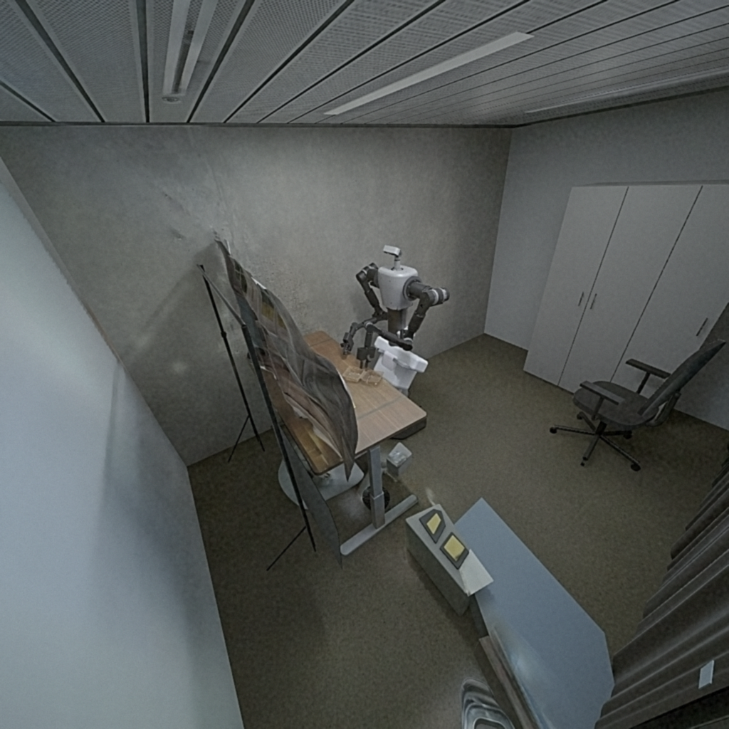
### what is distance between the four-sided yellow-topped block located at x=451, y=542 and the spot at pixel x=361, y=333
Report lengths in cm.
206 centimetres

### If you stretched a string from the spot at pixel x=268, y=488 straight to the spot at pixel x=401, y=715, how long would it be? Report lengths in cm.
154 centimetres

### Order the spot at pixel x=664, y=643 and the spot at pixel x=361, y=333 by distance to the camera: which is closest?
the spot at pixel x=664, y=643

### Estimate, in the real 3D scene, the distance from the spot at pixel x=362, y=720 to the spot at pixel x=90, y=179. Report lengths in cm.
309 centimetres

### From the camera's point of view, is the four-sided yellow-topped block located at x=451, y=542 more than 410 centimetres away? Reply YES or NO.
NO

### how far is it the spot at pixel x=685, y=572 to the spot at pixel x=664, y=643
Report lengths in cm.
44 centimetres

